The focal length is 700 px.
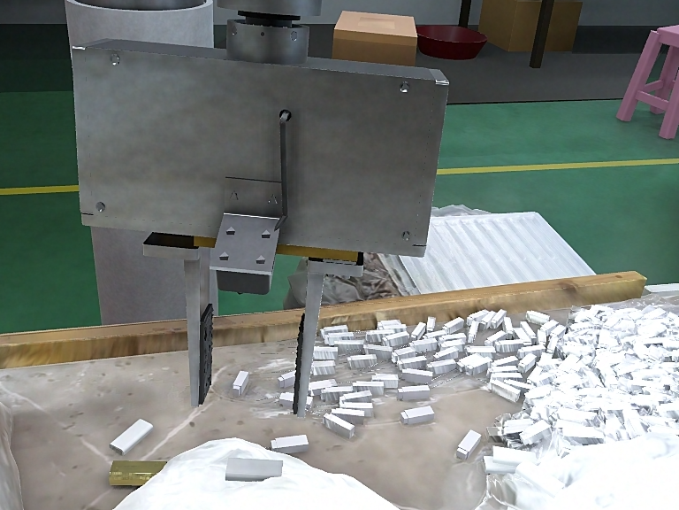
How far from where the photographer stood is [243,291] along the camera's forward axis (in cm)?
31.5

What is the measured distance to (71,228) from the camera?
2124 millimetres

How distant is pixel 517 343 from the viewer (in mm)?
654

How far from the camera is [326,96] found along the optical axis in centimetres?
30.7

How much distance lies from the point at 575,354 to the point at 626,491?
194 millimetres

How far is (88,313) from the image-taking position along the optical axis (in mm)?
1745

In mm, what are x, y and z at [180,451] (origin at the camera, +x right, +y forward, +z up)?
(-118, 521, -146)

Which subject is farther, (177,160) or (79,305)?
(79,305)

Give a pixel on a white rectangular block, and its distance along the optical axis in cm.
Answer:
(243, 472), 39.4 cm

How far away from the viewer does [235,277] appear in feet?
1.01

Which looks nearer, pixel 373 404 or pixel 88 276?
pixel 373 404

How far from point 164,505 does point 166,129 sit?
190mm

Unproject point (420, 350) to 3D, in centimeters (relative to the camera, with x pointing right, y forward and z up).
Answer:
(7.5, 64.6, -8.8)

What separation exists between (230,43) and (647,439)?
0.37m

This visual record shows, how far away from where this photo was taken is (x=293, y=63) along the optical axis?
12.25 inches

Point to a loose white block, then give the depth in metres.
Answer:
(353, 419), 0.556 metres

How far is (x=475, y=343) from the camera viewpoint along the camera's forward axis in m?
0.67

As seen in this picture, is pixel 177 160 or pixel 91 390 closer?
pixel 177 160

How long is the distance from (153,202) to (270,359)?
31.9 cm
